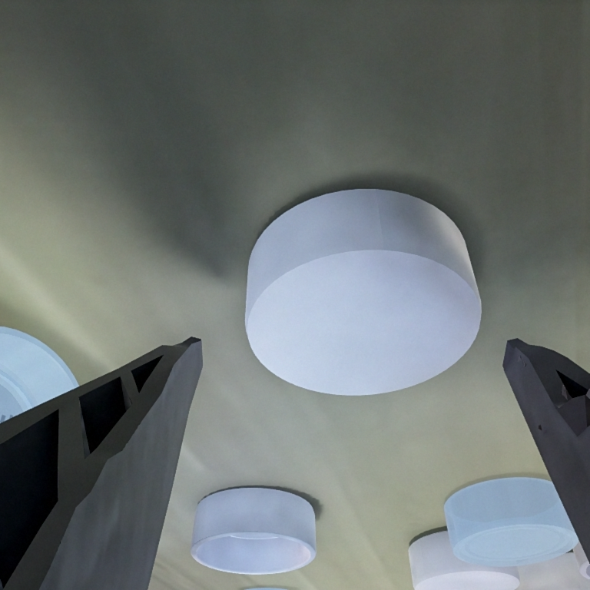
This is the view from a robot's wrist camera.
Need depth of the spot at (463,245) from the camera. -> 8.2 centimeters.
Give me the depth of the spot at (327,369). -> 9.0 centimeters.
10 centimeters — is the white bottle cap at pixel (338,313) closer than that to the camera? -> yes
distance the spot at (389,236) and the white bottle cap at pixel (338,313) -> It's about 1.3 centimeters.
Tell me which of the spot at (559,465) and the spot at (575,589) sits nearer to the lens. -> The spot at (559,465), by the look of it.
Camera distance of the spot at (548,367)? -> 7.4 centimeters or so.
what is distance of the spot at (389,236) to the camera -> I'd estimate 7.3 centimeters.
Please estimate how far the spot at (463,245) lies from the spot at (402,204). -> Approximately 1.2 centimeters.
